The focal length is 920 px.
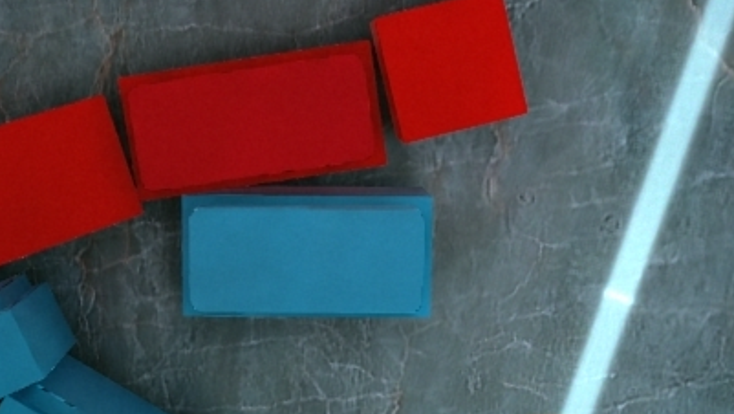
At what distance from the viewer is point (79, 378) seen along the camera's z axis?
0.797 ft

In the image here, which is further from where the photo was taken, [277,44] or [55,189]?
[277,44]

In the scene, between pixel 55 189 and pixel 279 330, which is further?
pixel 279 330

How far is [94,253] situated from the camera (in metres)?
0.251

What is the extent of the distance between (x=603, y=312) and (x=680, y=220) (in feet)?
0.107

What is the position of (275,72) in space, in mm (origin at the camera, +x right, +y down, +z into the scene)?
(-22, -33, 223)

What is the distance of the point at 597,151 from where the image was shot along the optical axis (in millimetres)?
255

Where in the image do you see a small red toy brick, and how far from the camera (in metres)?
(432,81), 0.226 metres

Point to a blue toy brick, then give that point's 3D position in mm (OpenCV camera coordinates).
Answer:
(246, 253), at (-30, 12, 229)

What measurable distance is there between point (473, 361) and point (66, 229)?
0.117 meters

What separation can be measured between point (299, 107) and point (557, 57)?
7.5 cm

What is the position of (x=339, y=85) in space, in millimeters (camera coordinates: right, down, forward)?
(-7, -30, 224)

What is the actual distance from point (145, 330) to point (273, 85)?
8.2cm

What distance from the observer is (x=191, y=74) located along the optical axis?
226 mm

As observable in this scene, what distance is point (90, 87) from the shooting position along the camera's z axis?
0.244m

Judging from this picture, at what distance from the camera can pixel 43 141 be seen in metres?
0.218

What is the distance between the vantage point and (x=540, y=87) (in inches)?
9.91

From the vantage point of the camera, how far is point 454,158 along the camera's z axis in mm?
253

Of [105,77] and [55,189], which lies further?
[105,77]
